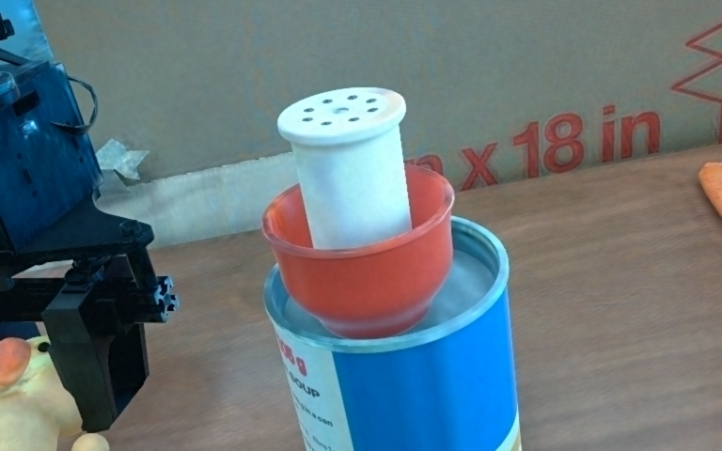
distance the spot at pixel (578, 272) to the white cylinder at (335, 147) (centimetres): 19.4
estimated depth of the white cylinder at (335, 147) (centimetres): 16.4
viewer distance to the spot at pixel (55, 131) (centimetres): 23.5
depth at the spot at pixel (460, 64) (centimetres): 38.5
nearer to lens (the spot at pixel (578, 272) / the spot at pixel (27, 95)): spot at pixel (27, 95)
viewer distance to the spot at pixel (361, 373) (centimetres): 17.9
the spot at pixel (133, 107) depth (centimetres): 38.1
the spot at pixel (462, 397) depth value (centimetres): 18.6
